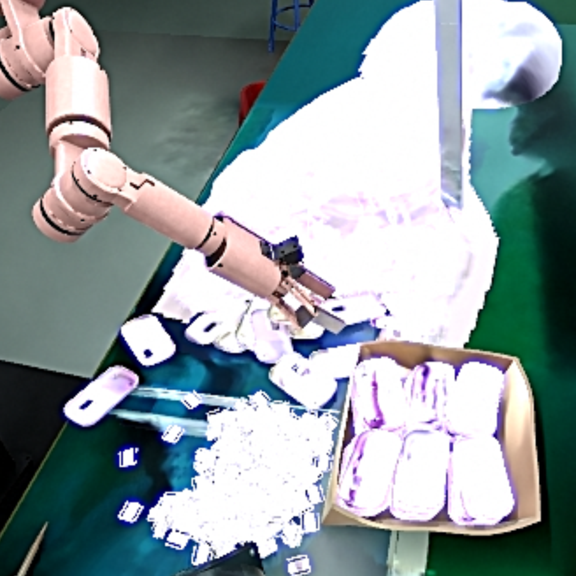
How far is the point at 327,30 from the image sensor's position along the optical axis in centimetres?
166.3

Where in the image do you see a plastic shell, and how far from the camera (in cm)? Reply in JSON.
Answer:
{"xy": [432, 387], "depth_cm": 76.3}

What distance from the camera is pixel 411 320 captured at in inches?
34.66

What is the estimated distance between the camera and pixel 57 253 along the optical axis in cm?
231.7

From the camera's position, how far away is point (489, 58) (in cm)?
132.9

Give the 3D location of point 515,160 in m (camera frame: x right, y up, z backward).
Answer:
(0.399, 0.223, -1.158)

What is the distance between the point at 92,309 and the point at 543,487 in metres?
1.644

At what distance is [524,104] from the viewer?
1.305 metres

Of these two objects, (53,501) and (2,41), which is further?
(2,41)

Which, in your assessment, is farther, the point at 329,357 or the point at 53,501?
the point at 329,357

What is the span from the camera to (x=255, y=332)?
2.937ft

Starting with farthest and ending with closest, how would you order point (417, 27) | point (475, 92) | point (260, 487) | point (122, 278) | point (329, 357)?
point (122, 278)
point (417, 27)
point (475, 92)
point (329, 357)
point (260, 487)

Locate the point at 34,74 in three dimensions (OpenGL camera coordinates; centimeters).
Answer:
(-30.3, 25.8, -87.2)

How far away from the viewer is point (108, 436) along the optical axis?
81.4 centimetres

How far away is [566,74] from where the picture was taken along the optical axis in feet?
4.553

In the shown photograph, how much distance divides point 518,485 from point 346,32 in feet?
4.206

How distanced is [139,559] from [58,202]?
1.200 feet

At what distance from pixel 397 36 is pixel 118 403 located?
0.992 meters
